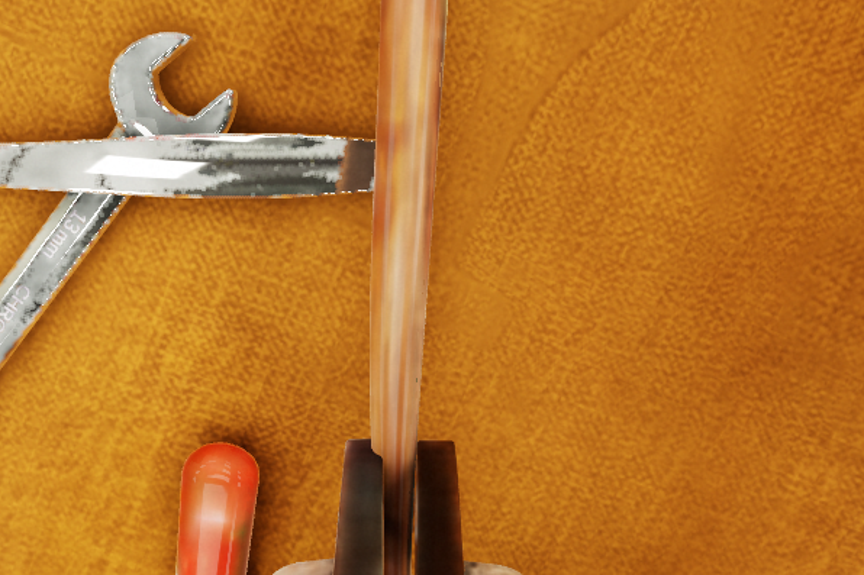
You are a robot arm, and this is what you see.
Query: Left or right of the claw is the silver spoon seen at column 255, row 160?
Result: left
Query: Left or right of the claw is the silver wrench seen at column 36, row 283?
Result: left
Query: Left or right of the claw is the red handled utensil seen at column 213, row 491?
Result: left
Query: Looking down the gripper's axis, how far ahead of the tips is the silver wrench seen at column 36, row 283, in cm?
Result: 3.9cm
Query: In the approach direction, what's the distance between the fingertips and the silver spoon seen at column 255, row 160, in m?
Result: 0.043m
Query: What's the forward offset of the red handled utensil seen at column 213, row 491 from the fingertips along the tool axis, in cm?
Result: 1.9cm
